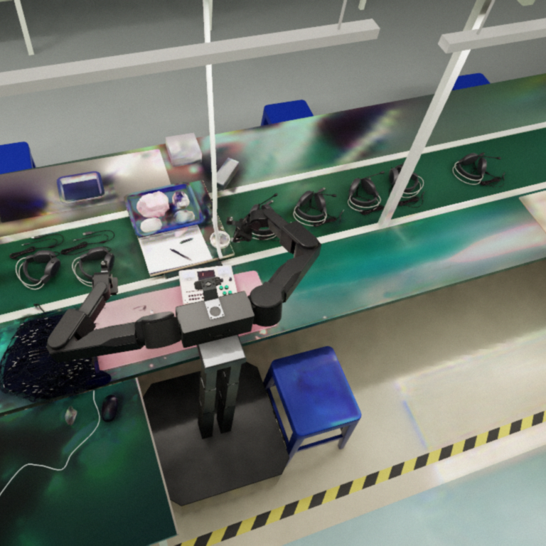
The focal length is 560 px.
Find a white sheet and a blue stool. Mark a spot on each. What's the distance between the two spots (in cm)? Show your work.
White sheet: pixel (197, 246), depth: about 265.3 cm
Blue stool: pixel (324, 392), depth: about 264.2 cm
Difference across the image: about 91.3 cm
Depth difference = 265.3 - 264.2 = 1.1 cm
Straight-line distance = sqrt(difference across the image^2 + depth difference^2) = sqrt(91.3^2 + 1.1^2) = 91.3 cm
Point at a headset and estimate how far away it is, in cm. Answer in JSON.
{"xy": [483, 161], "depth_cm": 311.2}
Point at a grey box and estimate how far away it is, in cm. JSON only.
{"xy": [222, 183], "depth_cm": 289.1}
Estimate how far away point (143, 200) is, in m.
2.700
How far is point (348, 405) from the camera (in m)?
2.617
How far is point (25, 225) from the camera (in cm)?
272.2
